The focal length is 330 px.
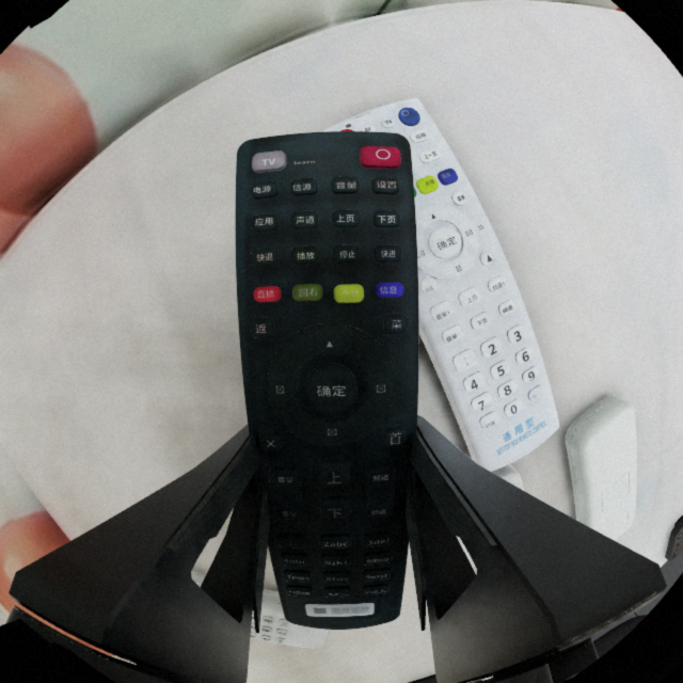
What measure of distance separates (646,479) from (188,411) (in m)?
0.345

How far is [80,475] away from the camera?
6.46 inches

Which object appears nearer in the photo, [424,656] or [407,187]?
[407,187]

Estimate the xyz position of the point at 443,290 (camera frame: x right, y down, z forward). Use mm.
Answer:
(42, -21, 130)

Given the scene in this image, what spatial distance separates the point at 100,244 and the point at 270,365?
0.470ft

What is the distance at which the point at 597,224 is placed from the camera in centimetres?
14.7

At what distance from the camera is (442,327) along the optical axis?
0.132 m

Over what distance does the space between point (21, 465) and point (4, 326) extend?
0.113 metres

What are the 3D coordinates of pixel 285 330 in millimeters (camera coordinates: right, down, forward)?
(-14, -3, 80)

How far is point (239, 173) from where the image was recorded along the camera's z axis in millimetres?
75

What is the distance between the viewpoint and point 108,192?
0.456 feet

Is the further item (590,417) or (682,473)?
(682,473)

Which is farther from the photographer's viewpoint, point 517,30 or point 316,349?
point 517,30

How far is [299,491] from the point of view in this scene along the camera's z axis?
8.5cm

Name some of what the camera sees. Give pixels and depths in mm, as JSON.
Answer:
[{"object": "black remote", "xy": [354, 331], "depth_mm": 79}, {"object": "white remote", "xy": [610, 512], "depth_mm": 152}]

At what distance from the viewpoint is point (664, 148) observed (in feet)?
0.449

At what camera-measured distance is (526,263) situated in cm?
15.0

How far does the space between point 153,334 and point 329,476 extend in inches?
4.79
